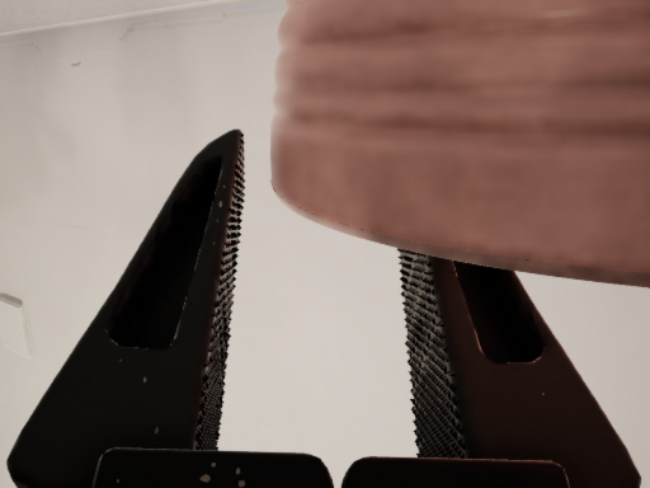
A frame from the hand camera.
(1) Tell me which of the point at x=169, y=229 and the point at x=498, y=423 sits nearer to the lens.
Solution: The point at x=498, y=423
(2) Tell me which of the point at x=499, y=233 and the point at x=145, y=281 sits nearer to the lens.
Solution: The point at x=499, y=233
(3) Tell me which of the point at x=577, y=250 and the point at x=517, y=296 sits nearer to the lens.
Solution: The point at x=577, y=250
